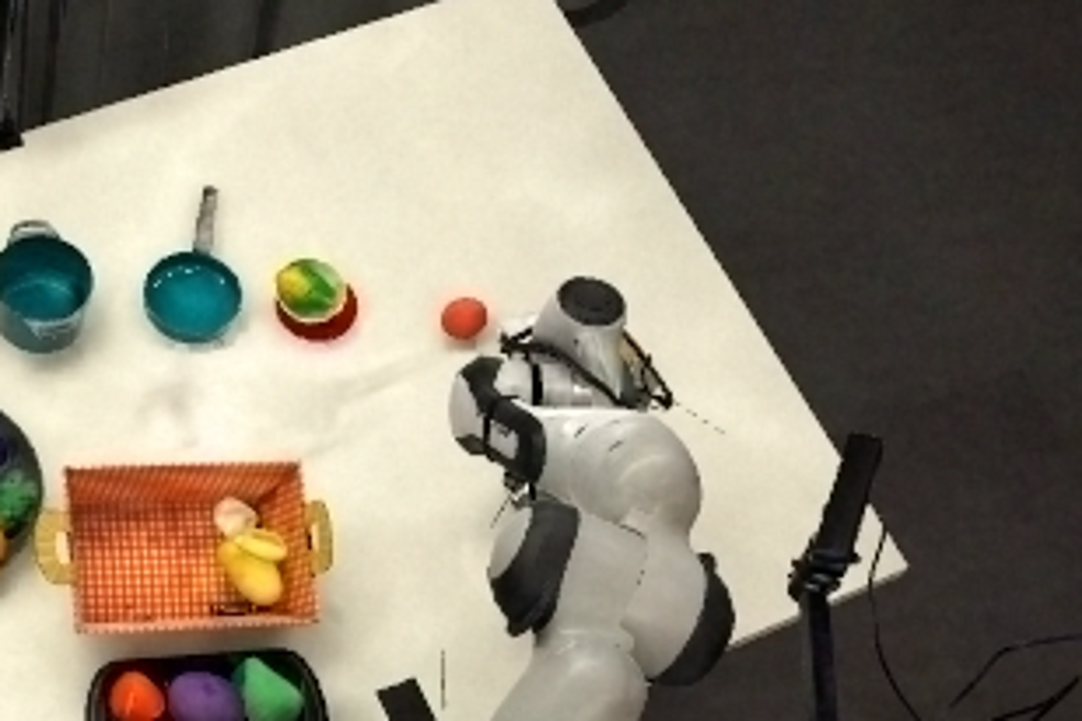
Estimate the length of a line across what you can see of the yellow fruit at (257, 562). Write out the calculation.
True size ≈ 10.9 cm
Edges: (213, 518), (283, 587)
Size in the image = √((283 - 213)² + (587 - 518)²) = 98 px
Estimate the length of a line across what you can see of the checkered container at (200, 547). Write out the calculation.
True size ≈ 31.5 cm
Edges: (35, 547), (332, 547)
Size in the image = 332 - 35 = 297 px
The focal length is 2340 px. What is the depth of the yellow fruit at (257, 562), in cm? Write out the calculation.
Depth = focal length × true size / size in the image = 2340 × 10.9 / 98 = 260.3 cm
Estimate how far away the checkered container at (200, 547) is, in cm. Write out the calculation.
Depth = focal length × true size / size in the image = 2340 × 31.5 / 297 = 248.2 cm
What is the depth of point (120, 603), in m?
2.51
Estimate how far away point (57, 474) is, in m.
2.60
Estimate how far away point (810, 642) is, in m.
2.27
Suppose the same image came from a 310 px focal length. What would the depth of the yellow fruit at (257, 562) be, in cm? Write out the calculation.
Depth = focal length × true size / size in the image = 310 × 10.9 / 98 = 34.5 cm
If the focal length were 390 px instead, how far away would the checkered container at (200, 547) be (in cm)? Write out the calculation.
Depth = focal length × true size / size in the image = 390 × 31.5 / 297 = 41.4 cm
